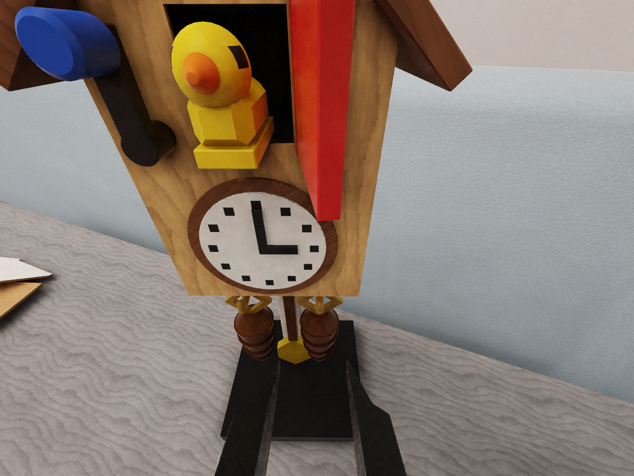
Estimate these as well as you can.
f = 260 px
camera distance: the weight at 321,333 less than the surface at 150,40? Reply YES or NO.
NO
camera distance: the pendulum at 299,354 less than the surface at 174,313? Reply YES or NO.
YES
camera distance: the surface at 458,314 less than the surface at 247,448? Reply YES or NO.
NO
camera distance: the surface at 286,126 less than the surface at 530,188? Reply YES or NO.
YES
how far away is the surface at 265,186 from the camera in this shot
[m]
about 0.072 m
how far the pendulum at 299,354 from the weight at 321,333
[m]
about 0.074 m
